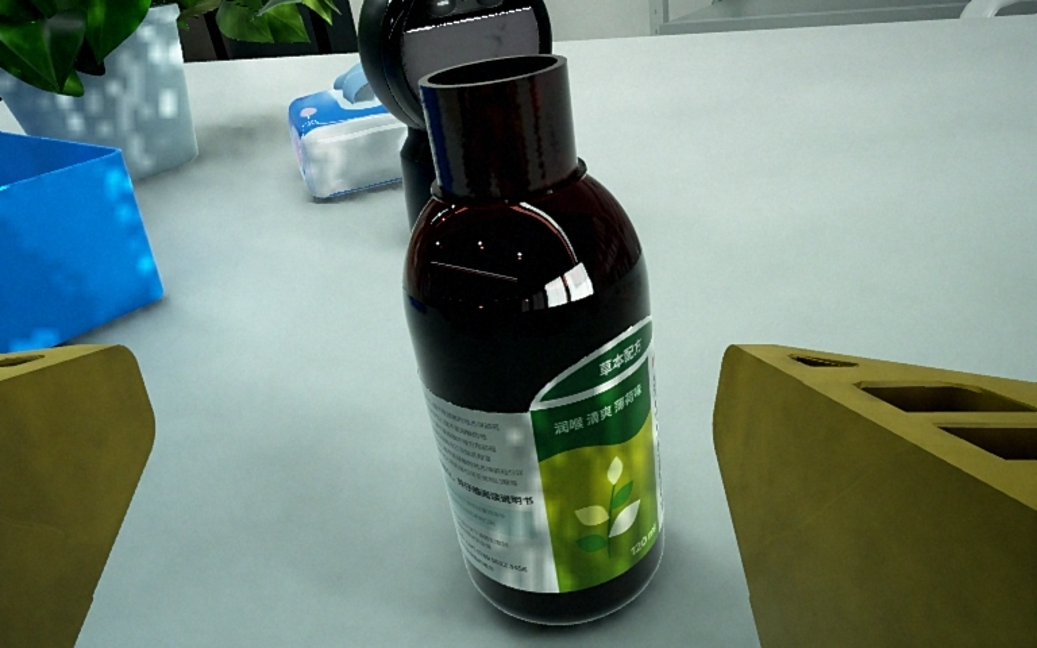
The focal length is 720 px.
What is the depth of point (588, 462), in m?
0.134
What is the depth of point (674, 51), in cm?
78.2
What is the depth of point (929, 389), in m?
0.066
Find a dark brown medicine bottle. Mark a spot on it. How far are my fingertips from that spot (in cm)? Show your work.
Where the fingertips would meet: at (431, 387), depth ≈ 9.0 cm
Dark brown medicine bottle: at (569, 536), depth ≈ 14.1 cm
Ahead = object depth − fingertip depth = 14.1 − 9.0 = 5.1 cm
Right of the fingertips ≈ 2.1 cm
Down from the fingertips ≈ 3.4 cm
Straight-line distance = √(ahead² + right² + down²) = √(5.1² + 2.1² + 3.4²) = 6.5 cm
